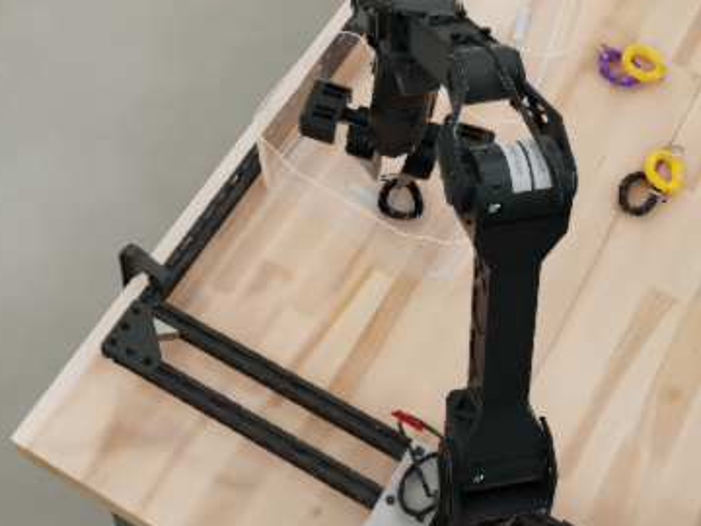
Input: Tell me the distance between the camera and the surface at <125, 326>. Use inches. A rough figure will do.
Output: Approximately 45 in.
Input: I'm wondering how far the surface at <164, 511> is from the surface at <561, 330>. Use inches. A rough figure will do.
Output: Approximately 17 in.
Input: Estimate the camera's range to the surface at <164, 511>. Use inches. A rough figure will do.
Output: Approximately 43 in.
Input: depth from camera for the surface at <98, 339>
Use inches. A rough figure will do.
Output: Approximately 46 in.
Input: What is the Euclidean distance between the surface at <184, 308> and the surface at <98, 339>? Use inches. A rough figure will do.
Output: Approximately 4 in.
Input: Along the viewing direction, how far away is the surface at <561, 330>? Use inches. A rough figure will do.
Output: Approximately 48 in.
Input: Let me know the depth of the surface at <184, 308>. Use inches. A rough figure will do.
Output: Approximately 47 in.
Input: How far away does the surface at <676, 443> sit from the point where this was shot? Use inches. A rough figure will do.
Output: Approximately 46 in.
